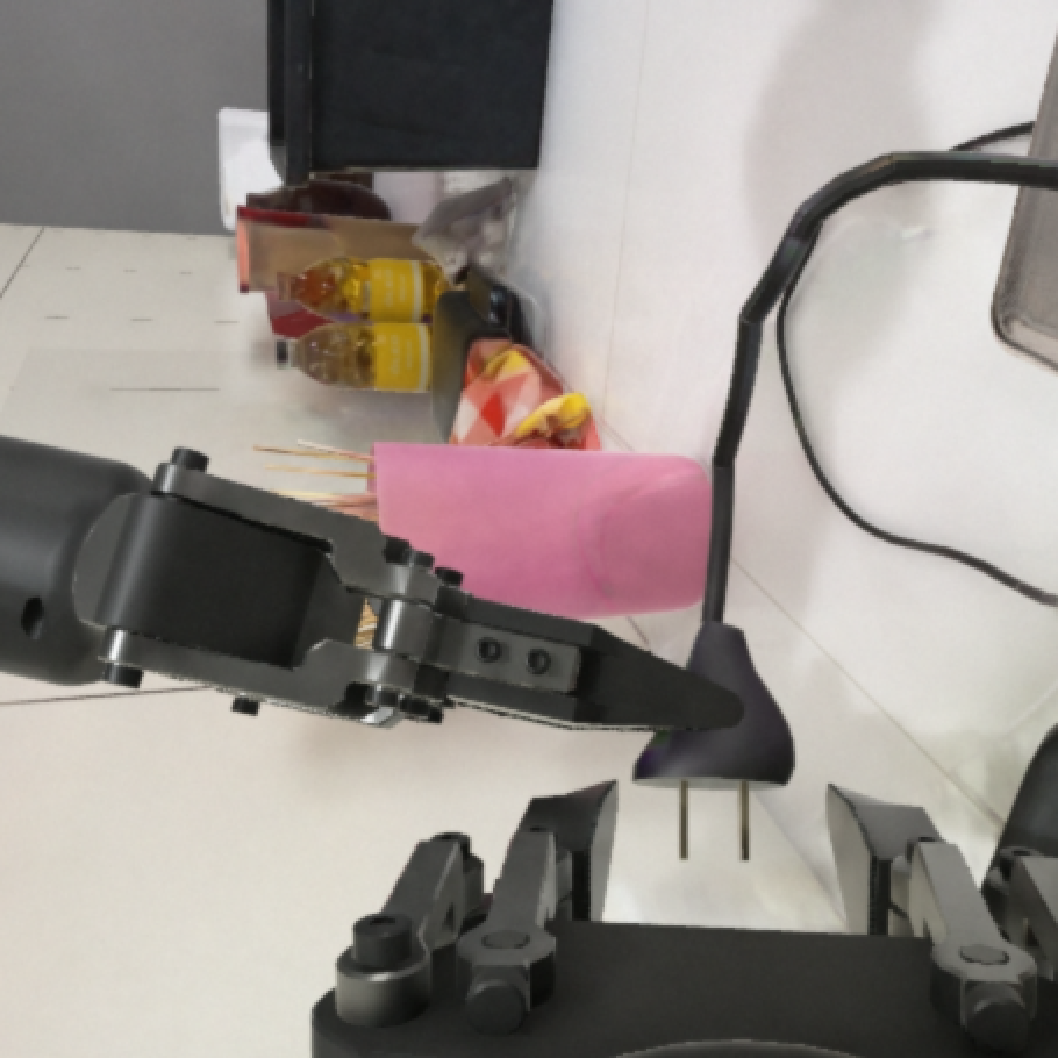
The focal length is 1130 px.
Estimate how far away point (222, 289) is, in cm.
197.2
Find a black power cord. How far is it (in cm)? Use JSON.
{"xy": [763, 294], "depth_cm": 20.7}
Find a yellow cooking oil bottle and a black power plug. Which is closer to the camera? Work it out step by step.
Yellow cooking oil bottle: pixel (366, 356), depth ≈ 136.8 cm
Black power plug: pixel (724, 649), depth ≈ 24.3 cm
Compare the depths: 24.3 < 136.8
Closer to the camera: black power plug
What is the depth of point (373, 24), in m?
1.05
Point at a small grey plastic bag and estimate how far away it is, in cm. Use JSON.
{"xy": [489, 217], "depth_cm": 128.4}
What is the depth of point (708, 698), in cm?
23.4
